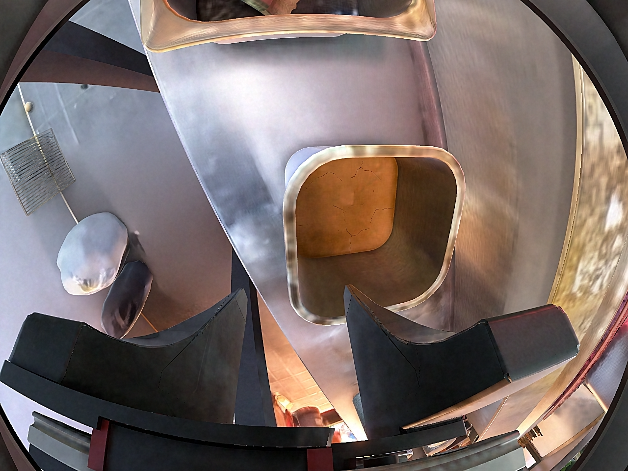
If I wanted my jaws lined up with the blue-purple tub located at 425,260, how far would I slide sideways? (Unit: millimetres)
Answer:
Right 112 millimeters
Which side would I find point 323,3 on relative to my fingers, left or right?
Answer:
Right
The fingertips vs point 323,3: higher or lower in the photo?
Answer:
Lower
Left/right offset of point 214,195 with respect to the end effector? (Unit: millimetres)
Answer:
Left 77 millimeters
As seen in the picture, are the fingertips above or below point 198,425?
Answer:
Above
